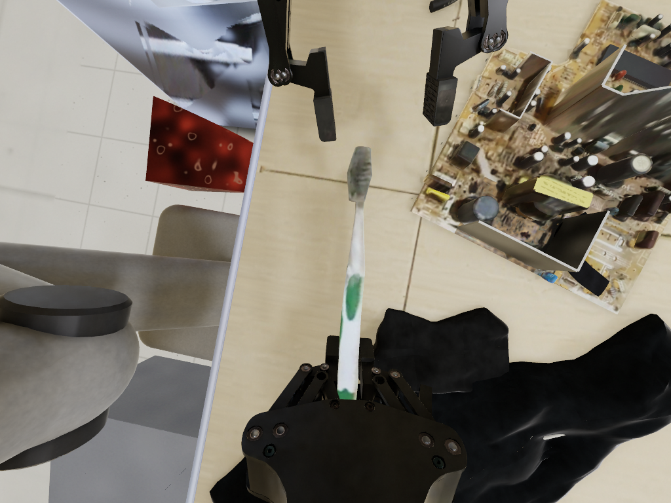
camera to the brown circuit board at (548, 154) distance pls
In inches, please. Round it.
9 inches
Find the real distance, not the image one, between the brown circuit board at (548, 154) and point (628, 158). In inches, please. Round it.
2 inches
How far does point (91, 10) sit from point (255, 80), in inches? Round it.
14 inches
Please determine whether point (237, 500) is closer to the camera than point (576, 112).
no
